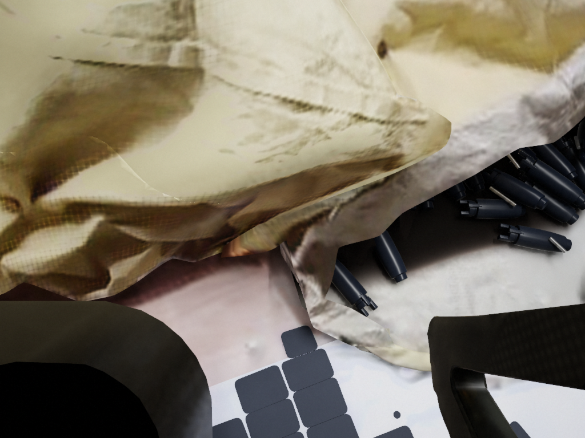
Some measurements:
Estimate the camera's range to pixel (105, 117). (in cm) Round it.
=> About 25cm from the camera.
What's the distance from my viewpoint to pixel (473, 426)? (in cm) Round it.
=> The camera is 8cm from pixel (473, 426).
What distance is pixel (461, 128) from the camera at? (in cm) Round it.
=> Close to 30cm.
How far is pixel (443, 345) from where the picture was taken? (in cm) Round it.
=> The camera is 9cm from pixel (443, 345).
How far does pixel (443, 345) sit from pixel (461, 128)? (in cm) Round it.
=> Roughly 25cm.
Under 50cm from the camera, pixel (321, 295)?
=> yes
